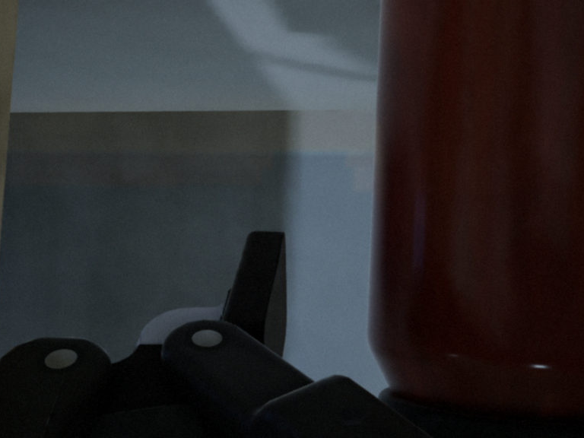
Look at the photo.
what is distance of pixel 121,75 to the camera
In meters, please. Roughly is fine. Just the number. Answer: 0.37
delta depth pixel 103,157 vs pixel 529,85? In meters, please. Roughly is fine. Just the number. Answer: 0.31
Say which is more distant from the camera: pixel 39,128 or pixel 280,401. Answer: pixel 39,128
